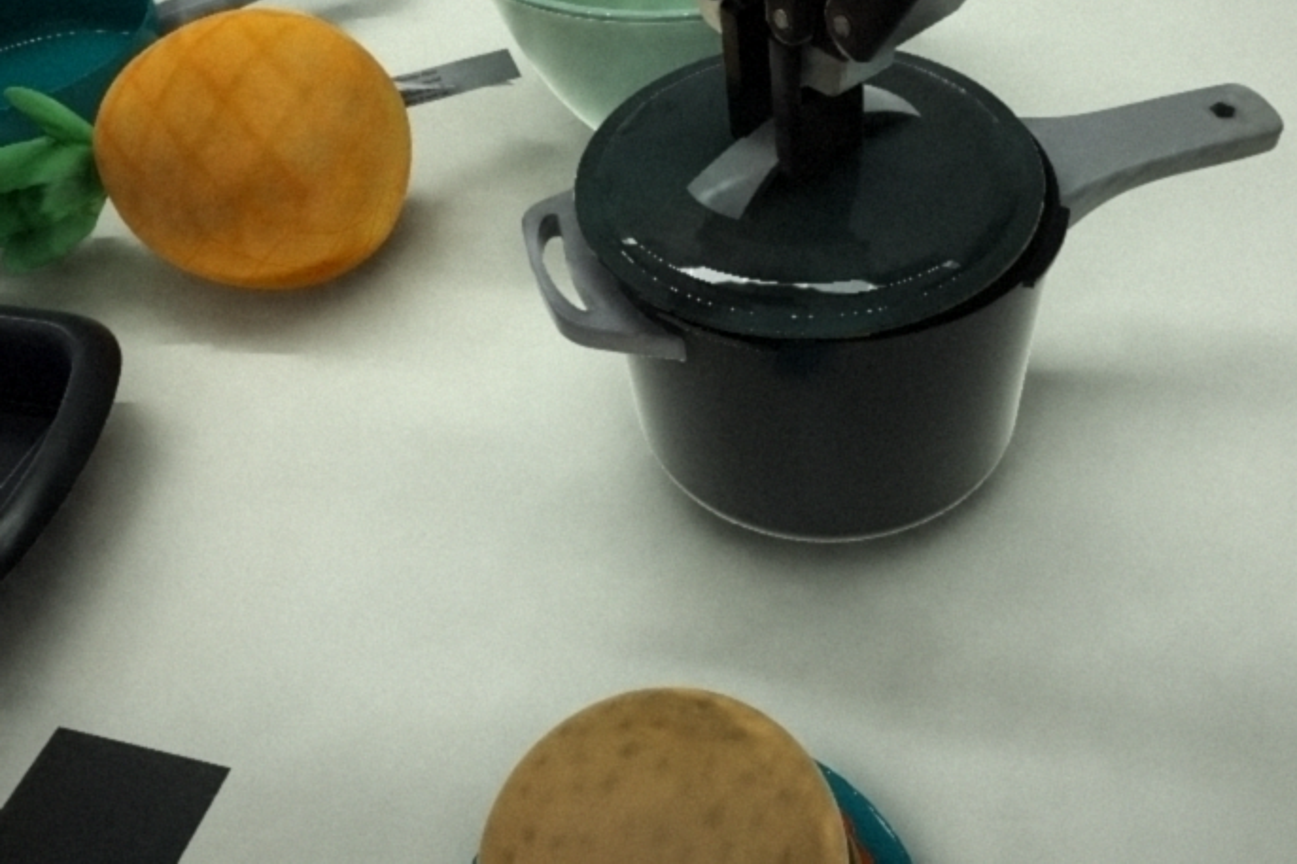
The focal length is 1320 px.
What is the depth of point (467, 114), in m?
0.510
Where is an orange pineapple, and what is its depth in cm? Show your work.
Position in the image: (248, 120)
Edges: (248, 287), (268, 7)
Apparent size = √((268 - 248)² + (287 - 7)²) = 281 px
Real size ≈ 8.9 cm
Depth = focal length · real size / apparent size = 1320 · 8.9 / 281 = 41.8 cm
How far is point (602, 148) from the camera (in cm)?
32.7
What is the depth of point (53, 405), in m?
0.409
